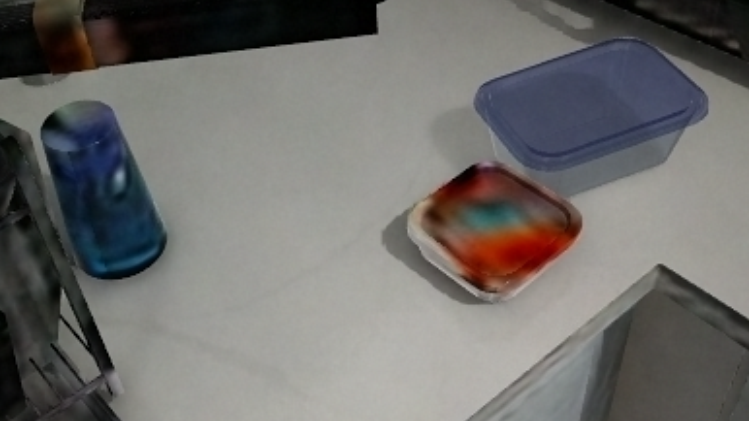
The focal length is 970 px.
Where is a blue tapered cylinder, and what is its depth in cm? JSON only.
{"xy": [101, 222], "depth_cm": 75.6}
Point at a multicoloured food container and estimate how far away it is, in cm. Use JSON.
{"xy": [522, 222], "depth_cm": 73.5}
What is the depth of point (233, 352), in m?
0.732
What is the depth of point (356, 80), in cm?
92.9
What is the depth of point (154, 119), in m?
0.933
